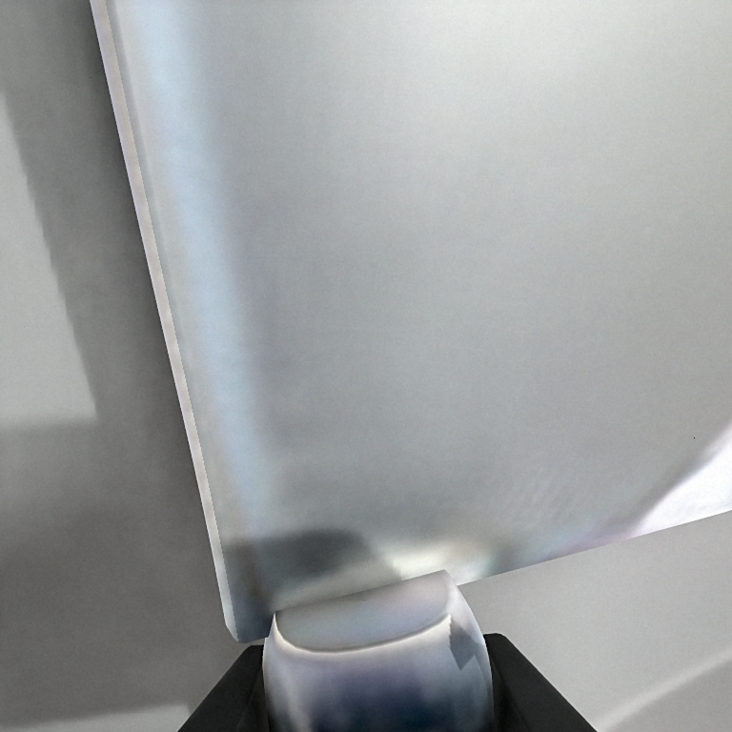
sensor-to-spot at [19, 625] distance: 0.127 metres
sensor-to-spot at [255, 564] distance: 0.079 metres
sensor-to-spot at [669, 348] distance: 0.075 metres
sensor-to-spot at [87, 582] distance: 0.124 metres
